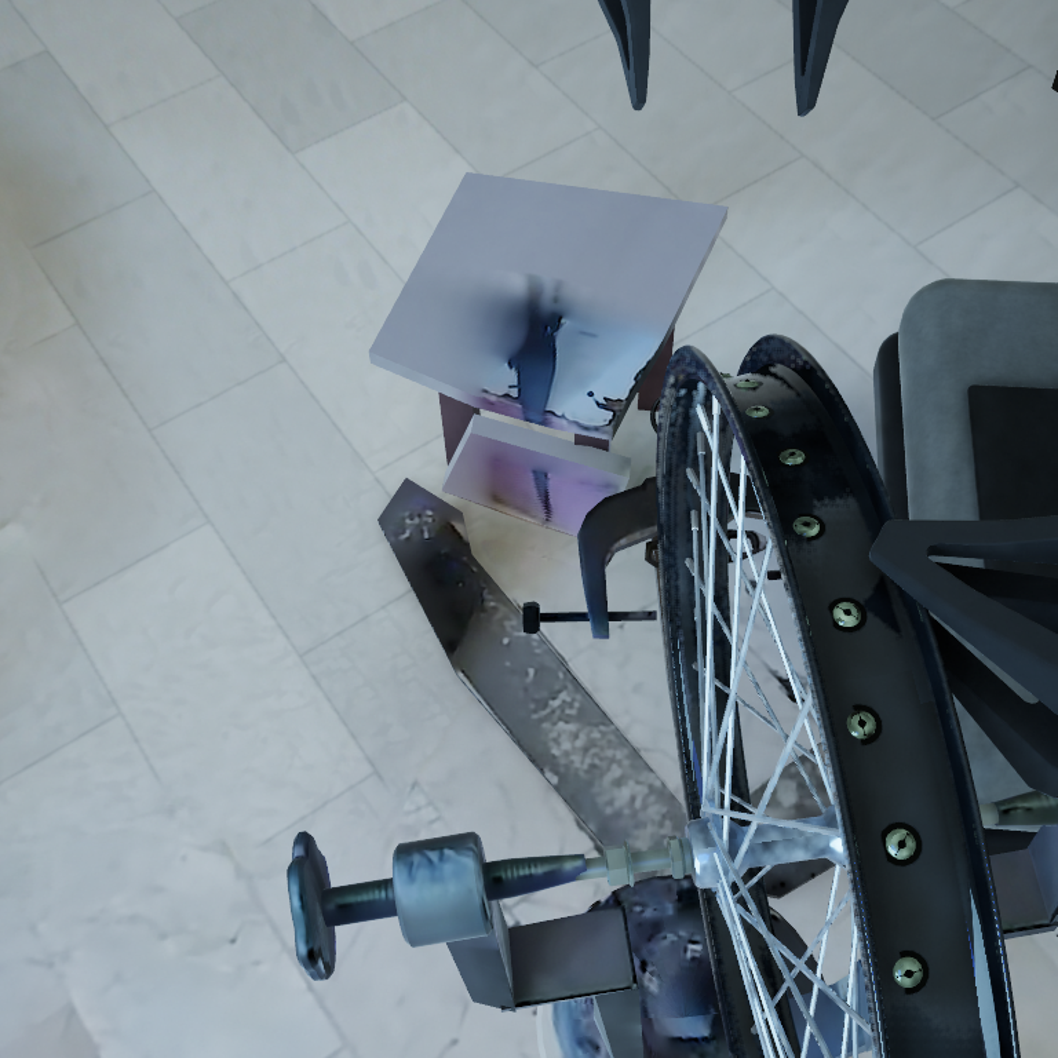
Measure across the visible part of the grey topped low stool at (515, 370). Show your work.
Real size ~ 28.4 cm
Edges: (467, 499), (584, 187)
Size in the image = sqrt((584 - 467)**2 + (499 - 187)**2) = 333 px
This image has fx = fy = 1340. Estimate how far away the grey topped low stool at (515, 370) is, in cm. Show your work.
Depth = focal length * real size / size in the image = 1340 * 28.4 / 333 = 114.3 cm
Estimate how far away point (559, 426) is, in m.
1.014
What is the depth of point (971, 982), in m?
0.368
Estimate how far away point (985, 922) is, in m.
0.364
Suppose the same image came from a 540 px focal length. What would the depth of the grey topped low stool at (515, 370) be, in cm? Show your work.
Depth = focal length * real size / size in the image = 540 * 28.4 / 333 = 46.1 cm
